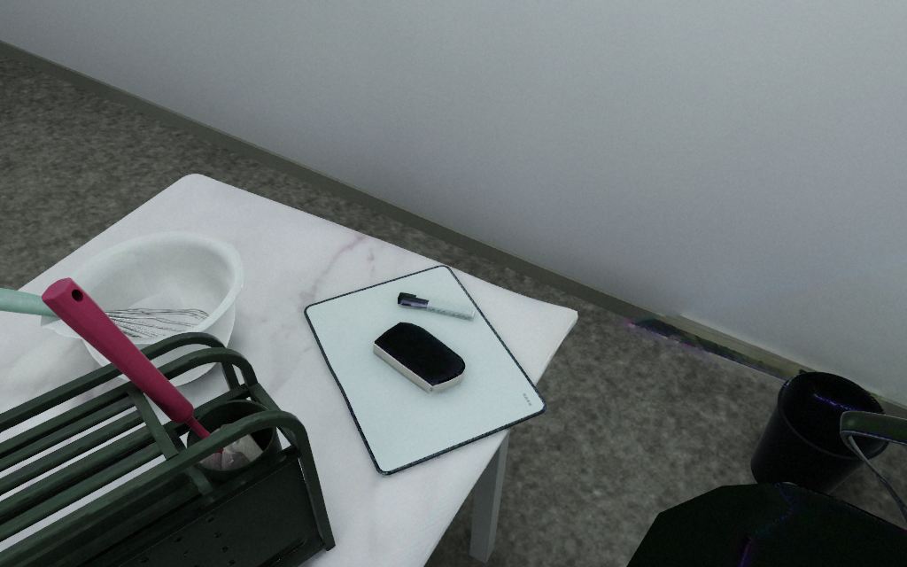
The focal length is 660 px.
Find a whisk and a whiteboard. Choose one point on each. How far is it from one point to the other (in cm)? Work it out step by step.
Whisk: at (112, 318), depth ≈ 78.3 cm
Whiteboard: at (397, 446), depth ≈ 78.3 cm
Gap across the image ≈ 36.8 cm
Depth gap = 78.3 - 78.3 = 0.0 cm
Total distance = √(gap across the image² + depth gap²) = √(36.8² + 0.0²) = 36.8 cm
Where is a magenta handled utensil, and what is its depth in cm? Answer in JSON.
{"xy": [103, 340], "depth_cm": 47.5}
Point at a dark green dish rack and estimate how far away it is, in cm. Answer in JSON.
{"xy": [125, 522], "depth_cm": 70.3}
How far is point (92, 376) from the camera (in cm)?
59.4
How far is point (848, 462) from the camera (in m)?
1.33
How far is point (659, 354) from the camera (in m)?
1.82
